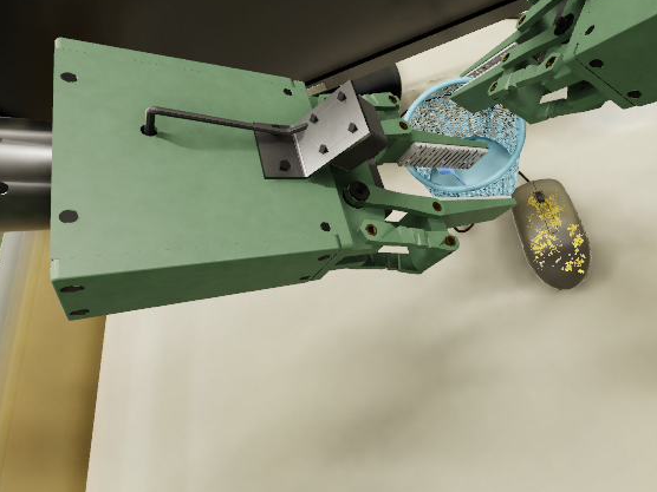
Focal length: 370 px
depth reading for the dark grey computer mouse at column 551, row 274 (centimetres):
33.1
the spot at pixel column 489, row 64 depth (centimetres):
22.7
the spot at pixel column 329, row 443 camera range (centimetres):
43.0
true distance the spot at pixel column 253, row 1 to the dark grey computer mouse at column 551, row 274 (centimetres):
36.5
